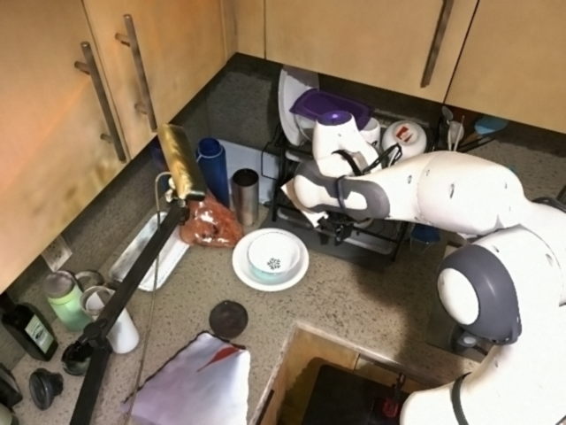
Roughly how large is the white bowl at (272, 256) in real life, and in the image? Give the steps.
True size ≈ 13.7 cm
Edges: (258, 269), (290, 236)
Apparent size = sqrt((290 - 258)^2 + (269 - 236)^2) = 46 px
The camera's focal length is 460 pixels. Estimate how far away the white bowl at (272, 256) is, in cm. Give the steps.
Distance = focal length * true size / apparent size = 460 * 13.7 / 46 = 137.0 cm
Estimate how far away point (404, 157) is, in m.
1.198
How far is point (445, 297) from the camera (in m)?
0.540
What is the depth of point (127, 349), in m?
1.184
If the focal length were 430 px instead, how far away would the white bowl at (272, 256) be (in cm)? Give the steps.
Distance = focal length * true size / apparent size = 430 * 13.7 / 46 = 128.1 cm
